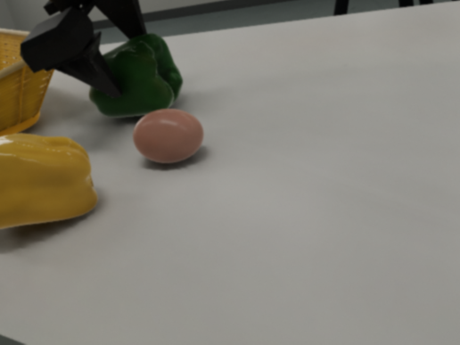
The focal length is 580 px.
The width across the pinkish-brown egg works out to 6 cm.
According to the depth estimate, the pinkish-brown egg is 45 cm from the camera.
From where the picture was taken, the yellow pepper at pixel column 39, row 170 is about 40 cm away.
